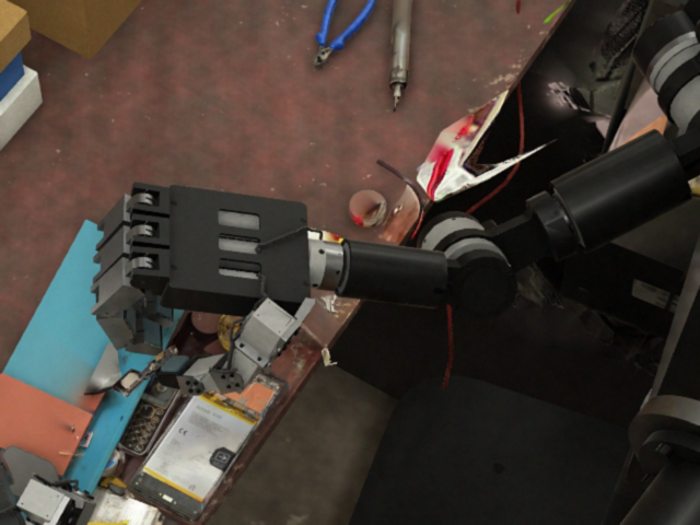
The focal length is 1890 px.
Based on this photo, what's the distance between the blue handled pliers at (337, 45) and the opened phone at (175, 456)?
Around 0.50 meters
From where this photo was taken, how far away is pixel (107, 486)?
Around 1.74 meters
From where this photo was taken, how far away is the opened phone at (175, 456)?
Around 1.75 meters
